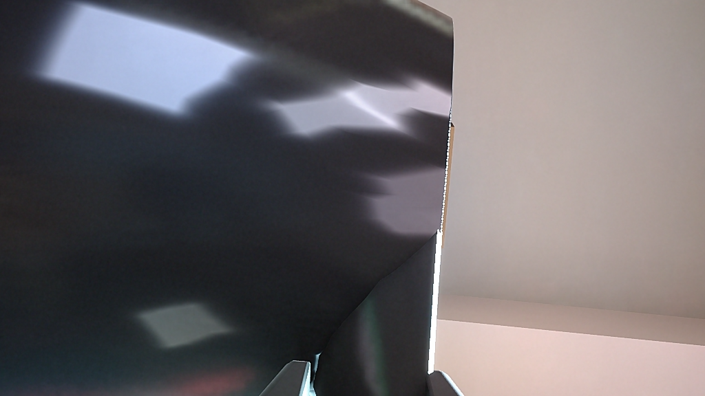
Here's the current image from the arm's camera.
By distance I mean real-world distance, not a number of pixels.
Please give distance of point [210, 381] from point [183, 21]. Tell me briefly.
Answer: approx 54 millimetres
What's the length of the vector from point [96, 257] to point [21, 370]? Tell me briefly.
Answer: Approximately 21 millimetres.
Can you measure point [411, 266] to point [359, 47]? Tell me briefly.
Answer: roughly 35 millimetres
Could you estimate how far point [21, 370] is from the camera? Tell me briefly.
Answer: 111 millimetres from the camera.
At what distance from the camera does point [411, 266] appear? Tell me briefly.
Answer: Close to 117 millimetres.
